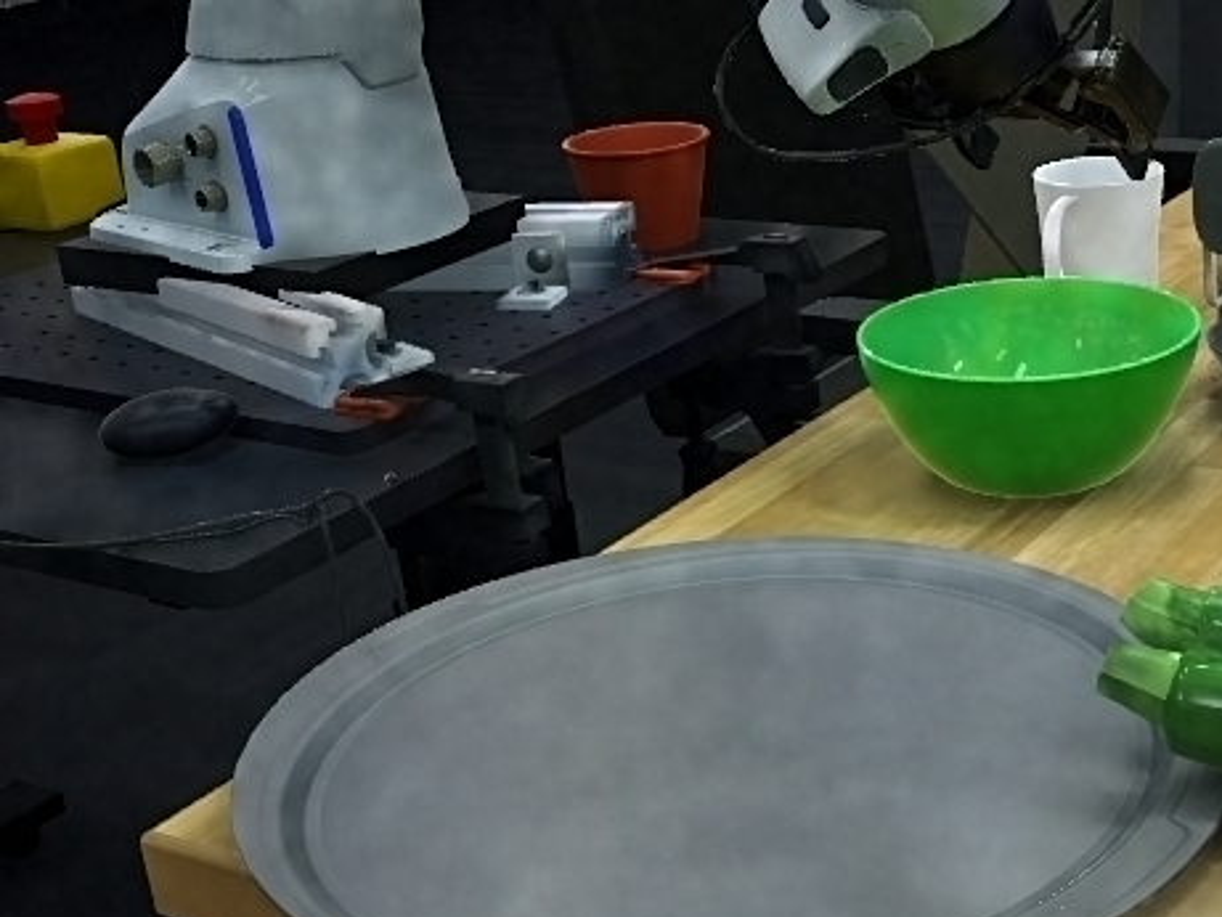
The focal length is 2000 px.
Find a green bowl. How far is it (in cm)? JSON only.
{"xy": [1040, 369], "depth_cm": 98.8}
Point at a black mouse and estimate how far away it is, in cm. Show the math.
Location: (160, 428)
Edges: (101, 440), (238, 406)
Span in the image = √((238 - 101)² + (440 - 406)²) = 141 px
True span ≈ 6.8 cm
Depth = focal length · true span / span in the image = 2000 · 6.8 / 141 = 96.5 cm
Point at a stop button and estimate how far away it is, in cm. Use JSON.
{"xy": [88, 170], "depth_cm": 149.4}
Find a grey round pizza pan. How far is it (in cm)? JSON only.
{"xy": [621, 722], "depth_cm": 72.8}
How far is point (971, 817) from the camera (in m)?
0.649
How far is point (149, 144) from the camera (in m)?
1.115
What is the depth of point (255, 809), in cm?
67.2
